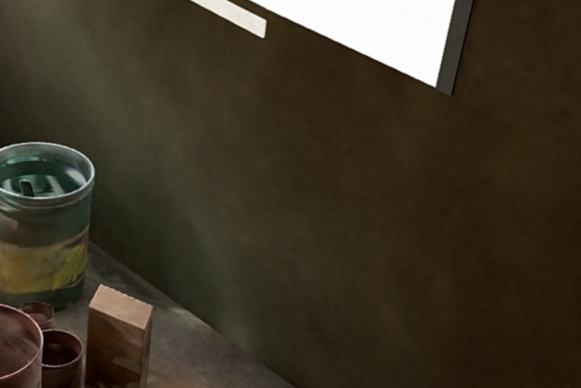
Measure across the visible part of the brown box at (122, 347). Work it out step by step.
Real size ≈ 9.3 cm
Endpoints: (86, 344), (149, 350)
Size in the image = √((149 - 86)² + (350 - 344)²) = 63 px
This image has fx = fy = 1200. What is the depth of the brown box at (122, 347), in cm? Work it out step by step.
Depth = focal length × real size / size in the image = 1200 × 9.3 / 63 = 177.1 cm
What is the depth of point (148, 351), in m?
1.76
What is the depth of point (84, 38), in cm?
204.2
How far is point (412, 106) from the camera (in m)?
1.52
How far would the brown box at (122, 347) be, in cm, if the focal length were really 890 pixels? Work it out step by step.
Depth = focal length × real size / size in the image = 890 × 9.3 / 63 = 131.4 cm
